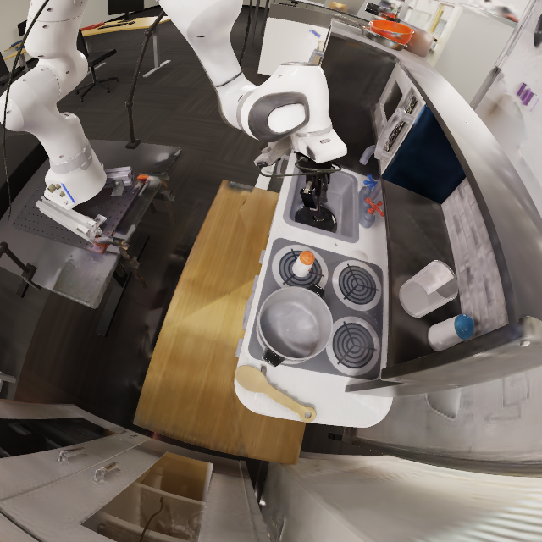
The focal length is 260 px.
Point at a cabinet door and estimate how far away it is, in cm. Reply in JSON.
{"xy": [36, 434], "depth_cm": 43.5}
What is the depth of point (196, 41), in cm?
28.4
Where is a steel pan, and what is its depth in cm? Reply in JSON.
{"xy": [390, 43], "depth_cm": 40.9}
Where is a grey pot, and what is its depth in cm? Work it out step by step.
Position in the image: (303, 334)
Opposite edges: (256, 332), (331, 315)
Span in pixels = sqrt((331 - 256)^2 + (332 - 315)^2) = 77 px
True span: about 12.9 cm
Distance = focal length * true span / span in pixels = 260 * 12.9 / 77 = 43.6 cm
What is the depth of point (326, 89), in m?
0.383
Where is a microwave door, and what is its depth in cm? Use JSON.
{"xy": [395, 96], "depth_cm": 41.5}
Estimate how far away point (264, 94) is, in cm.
35.3
